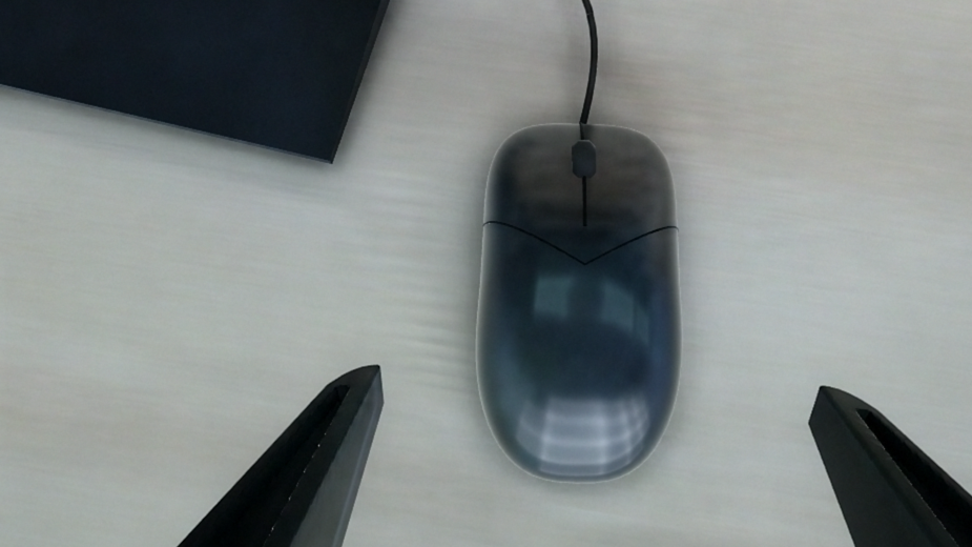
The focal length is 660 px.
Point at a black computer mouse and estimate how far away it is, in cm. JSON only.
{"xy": [574, 302], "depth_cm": 15.1}
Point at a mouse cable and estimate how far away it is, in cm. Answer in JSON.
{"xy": [586, 104], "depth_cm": 19.3}
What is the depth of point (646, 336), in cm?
15.2
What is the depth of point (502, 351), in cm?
15.4
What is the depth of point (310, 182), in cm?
19.3
